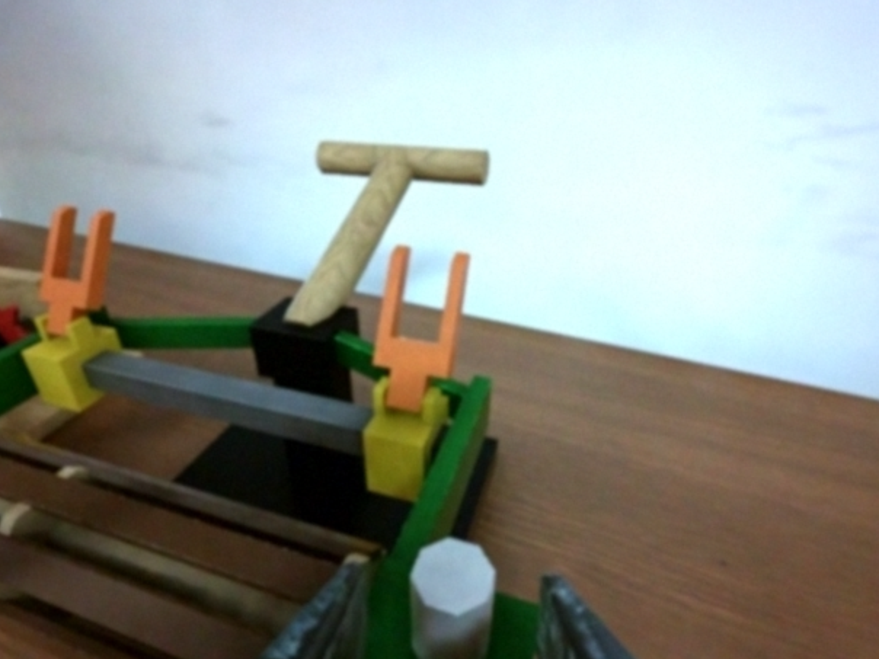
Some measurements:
left or right of the jaws: the point at column 821, row 431
Right.

Straight-line distance, gripper fingertips to the point at column 737, row 9 (millimetres)?
397 mm.

Is the point at column 655, row 338 leftward or rightward of the gripper?
Right.

